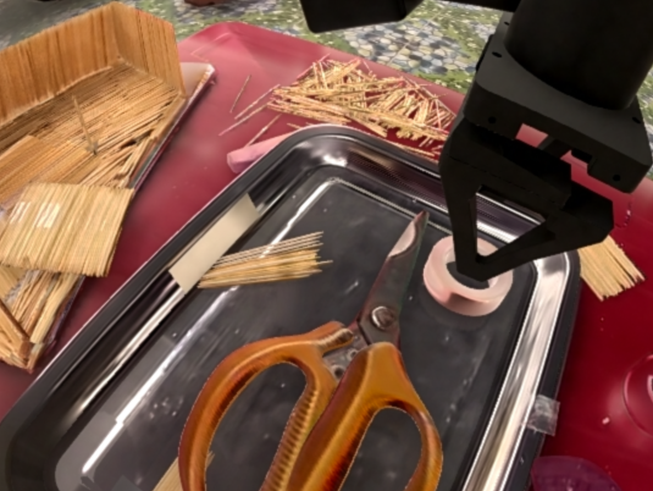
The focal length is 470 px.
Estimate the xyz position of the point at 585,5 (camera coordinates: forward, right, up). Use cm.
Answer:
(11.7, 7.8, 7.6)

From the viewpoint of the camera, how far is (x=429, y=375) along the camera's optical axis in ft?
0.734

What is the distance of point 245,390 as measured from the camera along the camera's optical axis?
0.211 meters

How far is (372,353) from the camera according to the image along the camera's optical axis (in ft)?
0.694

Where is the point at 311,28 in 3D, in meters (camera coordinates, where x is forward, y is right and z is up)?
(0.172, -0.007, 0.085)

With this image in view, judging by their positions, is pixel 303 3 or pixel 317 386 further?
pixel 317 386

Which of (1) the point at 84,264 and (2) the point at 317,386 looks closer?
(2) the point at 317,386

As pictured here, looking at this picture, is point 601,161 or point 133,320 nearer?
point 601,161

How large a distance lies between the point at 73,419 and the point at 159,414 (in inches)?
1.70

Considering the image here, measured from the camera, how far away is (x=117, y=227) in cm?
25.1

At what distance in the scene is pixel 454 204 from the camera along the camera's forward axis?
0.172 m

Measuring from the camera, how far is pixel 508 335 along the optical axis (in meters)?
0.244

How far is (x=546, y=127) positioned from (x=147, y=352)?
202mm

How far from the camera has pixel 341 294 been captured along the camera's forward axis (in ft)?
0.826

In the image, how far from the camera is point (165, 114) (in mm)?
332

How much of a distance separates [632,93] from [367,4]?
10.2 cm

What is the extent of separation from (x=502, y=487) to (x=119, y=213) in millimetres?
247
